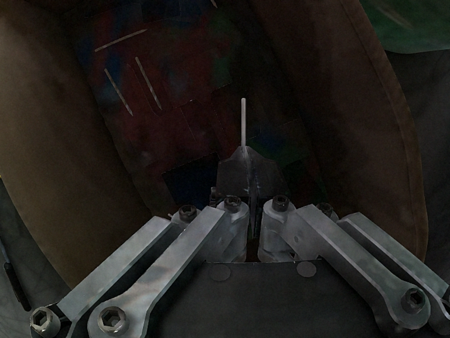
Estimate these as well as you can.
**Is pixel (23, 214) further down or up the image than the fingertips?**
Down.

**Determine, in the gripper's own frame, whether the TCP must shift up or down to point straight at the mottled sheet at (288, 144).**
Down.

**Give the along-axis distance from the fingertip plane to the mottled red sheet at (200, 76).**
9.5 cm.

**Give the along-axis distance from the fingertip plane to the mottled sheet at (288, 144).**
7.8 cm.

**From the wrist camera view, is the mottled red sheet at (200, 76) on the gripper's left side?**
Yep.

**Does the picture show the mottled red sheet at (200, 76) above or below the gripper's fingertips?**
Above.

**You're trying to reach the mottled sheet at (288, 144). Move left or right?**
Right.

